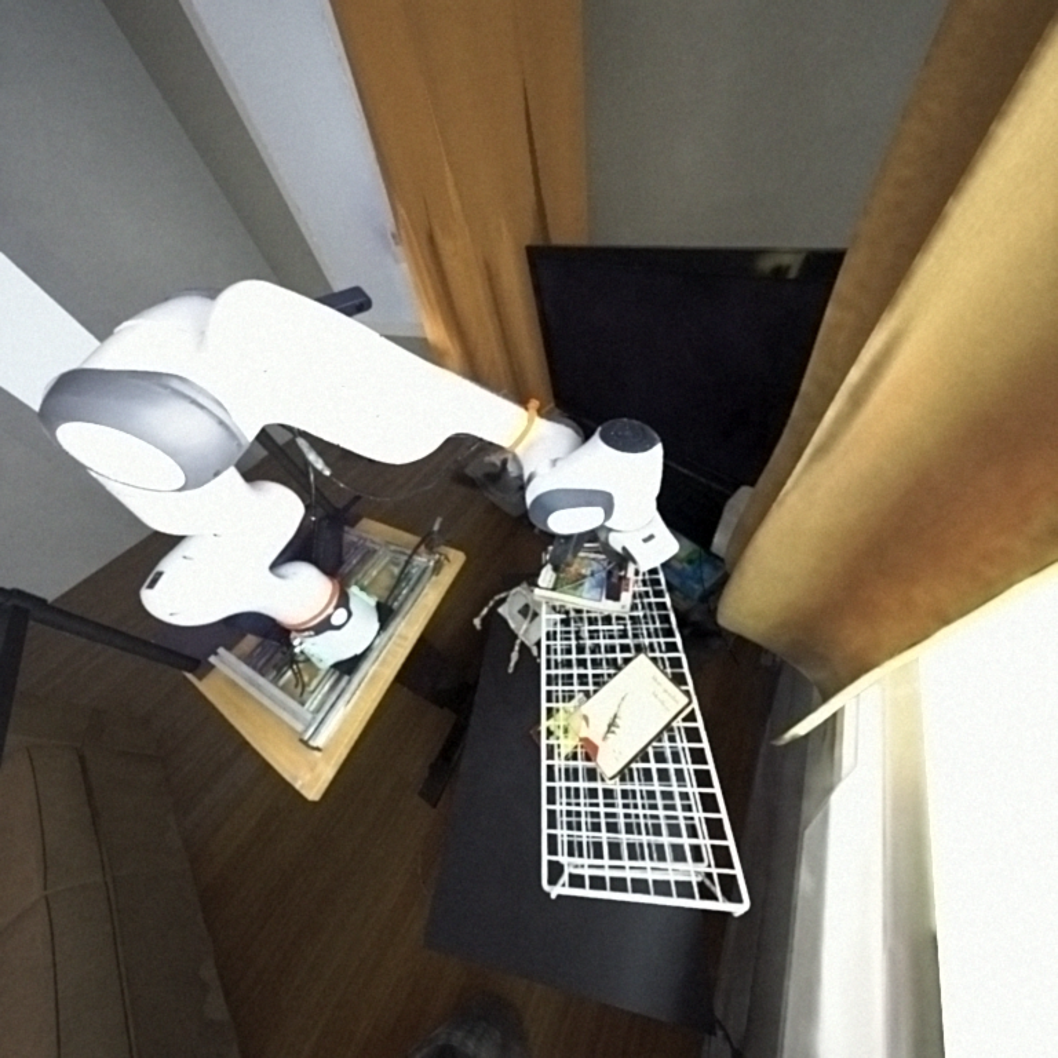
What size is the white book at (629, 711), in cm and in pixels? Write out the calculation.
True span ≈ 17.7 cm
Edge pixels: (587, 752), (667, 675)
Span in the image = √((667 − 587)² + (752 − 675)²) = 111 px
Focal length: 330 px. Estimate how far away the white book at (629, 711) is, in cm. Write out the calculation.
Depth = focal length × true span ÷ span in the image = 330 × 17.7 ÷ 111 = 52.6 cm
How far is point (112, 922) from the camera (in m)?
0.91
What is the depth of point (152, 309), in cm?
28.1
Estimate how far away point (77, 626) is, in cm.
66.9
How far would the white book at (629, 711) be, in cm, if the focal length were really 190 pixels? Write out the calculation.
Depth = focal length × true span ÷ span in the image = 190 × 17.7 ÷ 111 = 30.3 cm
